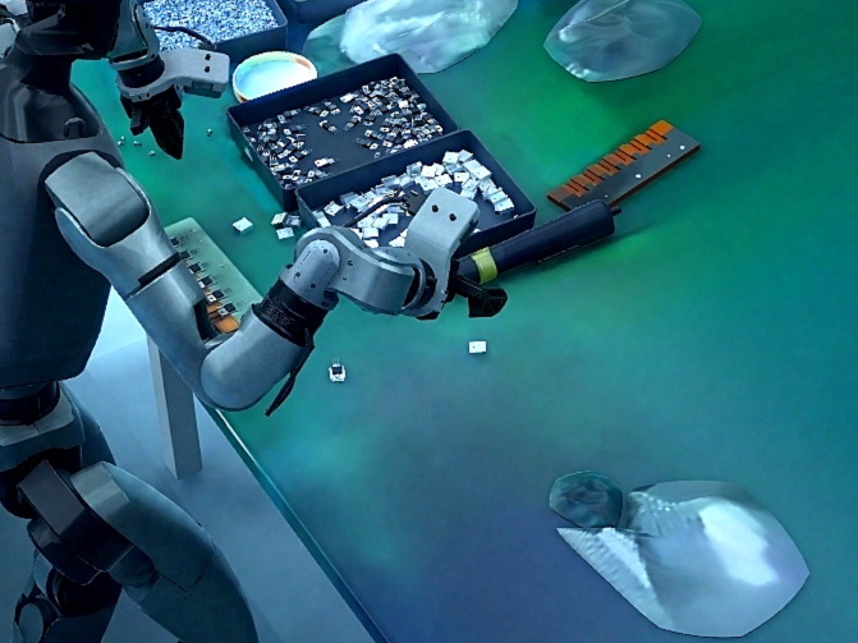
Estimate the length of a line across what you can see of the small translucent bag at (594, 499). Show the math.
True span: about 7.1 cm
Edge pixels: (549, 499), (622, 499)
Apparent span = 622 - 549 = 73 px
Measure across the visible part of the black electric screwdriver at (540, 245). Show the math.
True span: about 4.0 cm
Edge pixels: (533, 227), (547, 261)
Apparent span = sqrt((547 - 533)^2 + (261 - 227)^2) = 37 px
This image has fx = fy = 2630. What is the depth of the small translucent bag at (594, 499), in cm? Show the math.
Depth = focal length * true span / apparent span = 2630 * 7.1 / 73 = 255.8 cm
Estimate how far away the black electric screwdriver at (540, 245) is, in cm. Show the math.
Depth = focal length * true span / apparent span = 2630 * 4.0 / 37 = 284.3 cm
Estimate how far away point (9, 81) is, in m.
2.44
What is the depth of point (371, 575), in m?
2.51
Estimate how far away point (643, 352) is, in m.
2.73
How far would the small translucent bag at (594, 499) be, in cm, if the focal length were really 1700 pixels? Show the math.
Depth = focal length * true span / apparent span = 1700 * 7.1 / 73 = 165.3 cm
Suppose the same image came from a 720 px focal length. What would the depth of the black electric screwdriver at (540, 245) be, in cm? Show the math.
Depth = focal length * true span / apparent span = 720 * 4.0 / 37 = 77.8 cm
